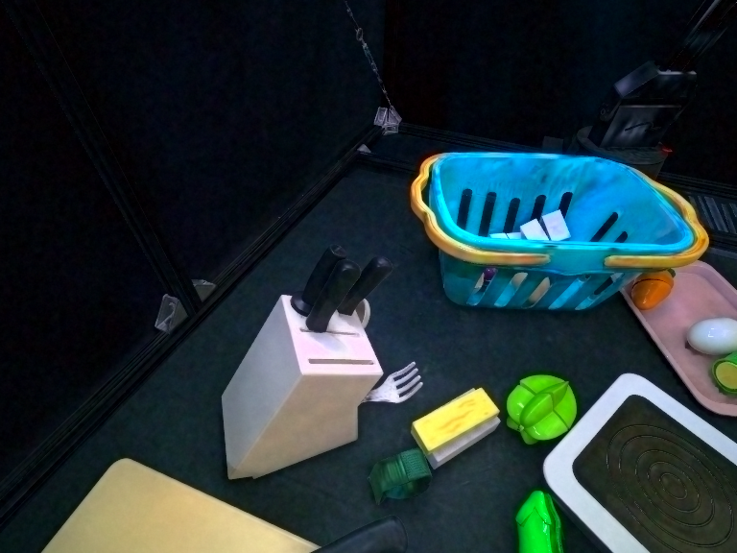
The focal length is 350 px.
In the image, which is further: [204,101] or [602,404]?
[204,101]

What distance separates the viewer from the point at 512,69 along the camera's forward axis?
2.162 feet

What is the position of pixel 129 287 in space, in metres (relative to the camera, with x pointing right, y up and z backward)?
(-0.228, -0.010, -0.333)

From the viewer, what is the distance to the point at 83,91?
23.6 cm

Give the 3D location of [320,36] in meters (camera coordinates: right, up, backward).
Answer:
(-0.068, 0.339, -0.495)

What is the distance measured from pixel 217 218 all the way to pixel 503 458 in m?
0.390

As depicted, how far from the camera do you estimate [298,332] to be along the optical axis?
0.780 feet

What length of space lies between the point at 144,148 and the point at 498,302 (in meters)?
0.406

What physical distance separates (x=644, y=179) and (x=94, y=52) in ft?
1.786

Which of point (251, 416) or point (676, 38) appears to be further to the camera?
point (676, 38)

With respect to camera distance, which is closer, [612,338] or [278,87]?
[612,338]

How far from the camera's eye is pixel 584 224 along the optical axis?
0.466 metres

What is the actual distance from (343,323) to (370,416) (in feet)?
0.389

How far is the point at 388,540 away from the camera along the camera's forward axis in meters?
0.165

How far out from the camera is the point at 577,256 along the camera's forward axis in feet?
1.034

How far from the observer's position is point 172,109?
1.051 feet

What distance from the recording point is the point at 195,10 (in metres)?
0.312
